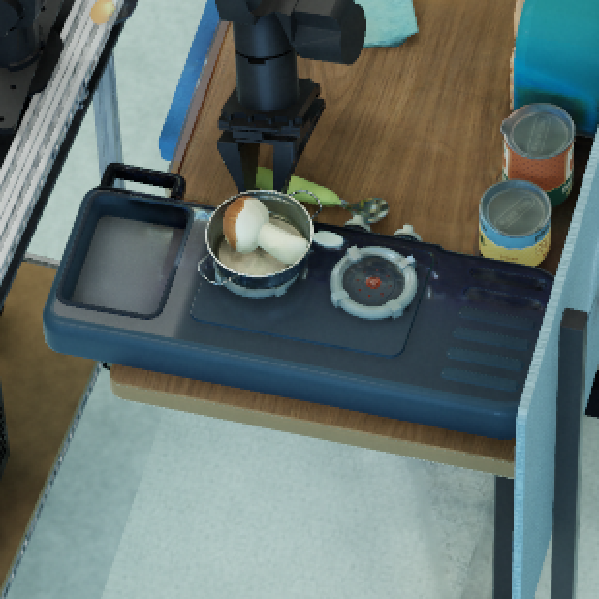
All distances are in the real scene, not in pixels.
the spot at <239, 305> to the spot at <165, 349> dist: 0.3 ft
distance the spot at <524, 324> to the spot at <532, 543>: 0.7 ft
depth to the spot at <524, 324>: 14.4 ft
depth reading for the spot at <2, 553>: 16.2 ft
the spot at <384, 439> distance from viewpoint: 14.4 ft
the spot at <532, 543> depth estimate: 14.1 ft
